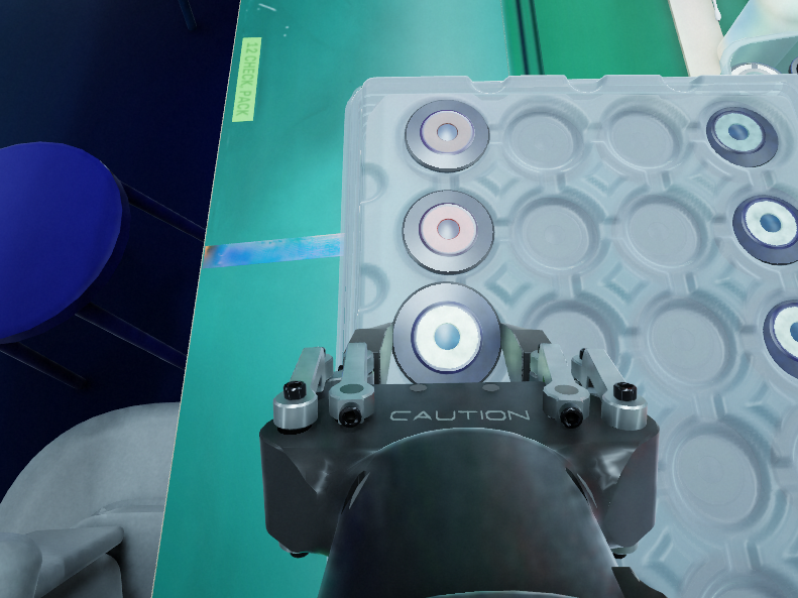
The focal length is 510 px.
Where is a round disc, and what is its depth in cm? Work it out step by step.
Pixel: (727, 135)
Endpoints: (708, 120), (775, 153)
Apparent size = sqrt((775 - 708)^2 + (153 - 120)^2) = 75 px
True size ≈ 4.3 cm
Depth = focal length * true size / apparent size = 510 * 4.3 / 75 = 29.2 cm
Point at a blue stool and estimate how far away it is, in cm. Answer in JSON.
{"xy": [14, 281], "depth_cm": 71.5}
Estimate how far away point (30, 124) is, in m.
1.372
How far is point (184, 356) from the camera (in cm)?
97.2
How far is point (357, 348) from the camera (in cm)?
15.3
